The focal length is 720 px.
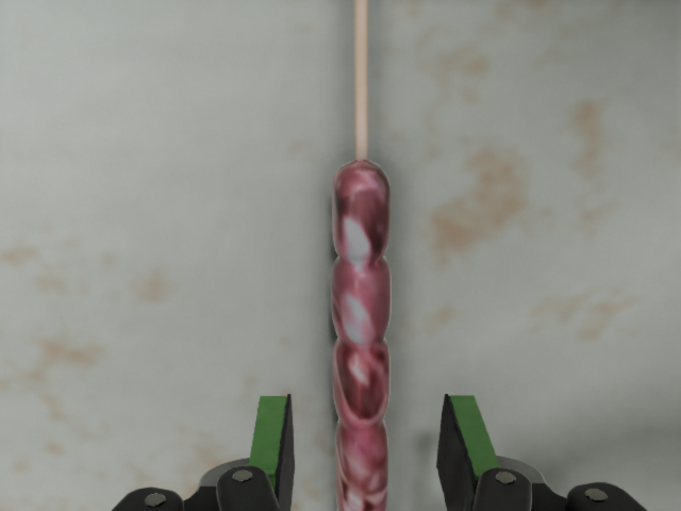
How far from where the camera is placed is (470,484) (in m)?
0.165

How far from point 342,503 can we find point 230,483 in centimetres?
9.4

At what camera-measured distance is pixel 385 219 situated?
214 millimetres

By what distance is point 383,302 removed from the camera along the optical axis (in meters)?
0.223

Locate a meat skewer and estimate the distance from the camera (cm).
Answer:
[364, 386], 22.6 cm

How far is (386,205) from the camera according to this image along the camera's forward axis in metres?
0.213

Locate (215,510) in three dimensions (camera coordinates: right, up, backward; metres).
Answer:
(-0.028, -0.057, -0.160)

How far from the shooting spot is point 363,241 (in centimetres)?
21.2

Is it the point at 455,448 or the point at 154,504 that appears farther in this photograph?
the point at 455,448

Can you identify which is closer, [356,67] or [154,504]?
[154,504]

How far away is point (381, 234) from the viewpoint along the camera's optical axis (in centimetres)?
21.4

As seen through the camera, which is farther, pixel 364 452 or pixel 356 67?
pixel 364 452

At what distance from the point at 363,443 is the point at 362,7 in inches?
5.27

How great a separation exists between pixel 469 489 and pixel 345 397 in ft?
0.230

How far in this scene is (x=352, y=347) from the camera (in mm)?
224

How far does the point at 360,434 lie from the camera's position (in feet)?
0.764

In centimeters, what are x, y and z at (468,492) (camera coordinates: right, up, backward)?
(3.0, -5.5, -16.7)
